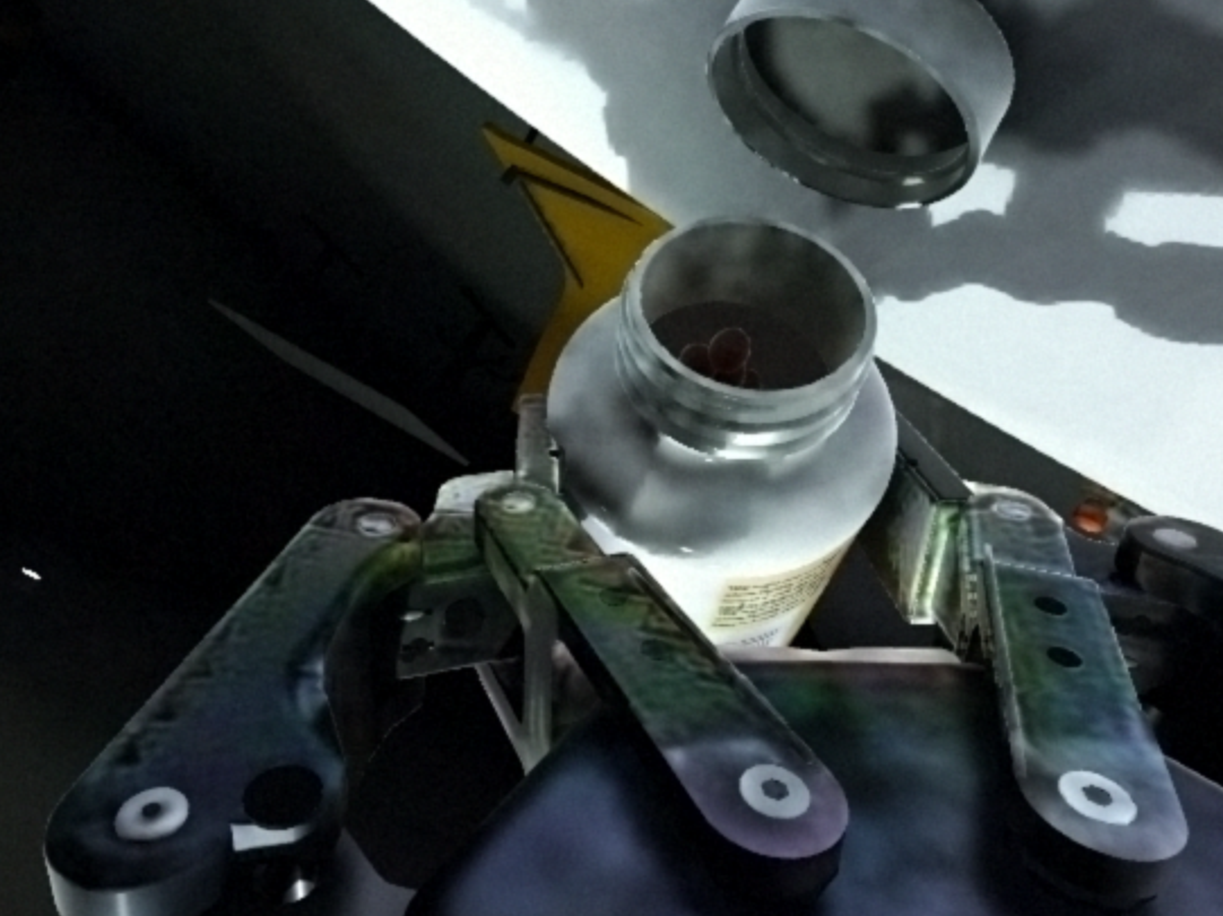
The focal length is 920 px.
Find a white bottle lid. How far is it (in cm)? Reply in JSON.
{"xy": [846, 123], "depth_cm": 14.3}
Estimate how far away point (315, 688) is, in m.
0.087
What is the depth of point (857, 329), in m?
0.130
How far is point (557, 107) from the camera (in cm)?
19.6
